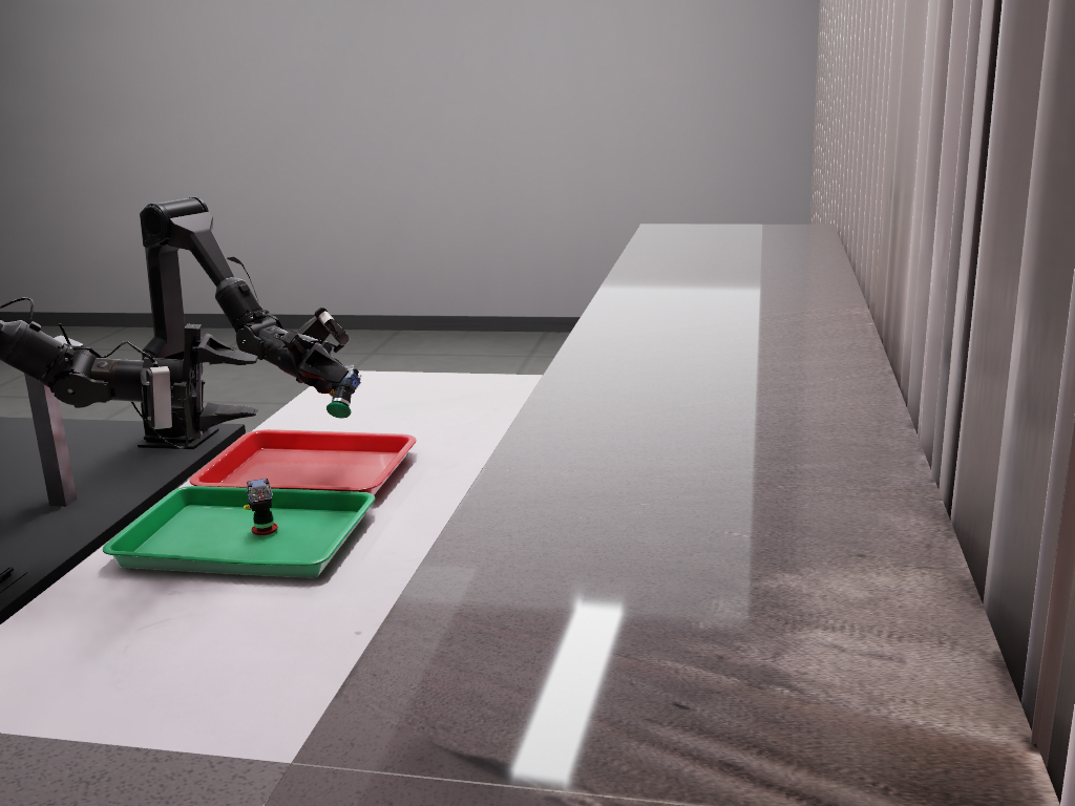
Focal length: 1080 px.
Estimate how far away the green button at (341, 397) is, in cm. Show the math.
True span ≈ 8.5 cm
Opposite edges: (335, 417), (352, 365)
Span in the image = √((352 - 335)² + (417 - 365)²) = 55 px
Depth = focal length · true span / span in the image = 1080 · 8.5 / 55 = 166.9 cm
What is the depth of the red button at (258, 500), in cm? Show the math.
True span ≈ 8.1 cm
Opposite edges: (255, 479), (263, 535)
Span in the image = √((263 - 255)² + (535 - 479)²) = 57 px
Depth = focal length · true span / span in the image = 1080 · 8.1 / 57 = 153.5 cm
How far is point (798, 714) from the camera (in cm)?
95.4
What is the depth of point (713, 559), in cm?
124.4
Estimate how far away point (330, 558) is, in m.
1.482
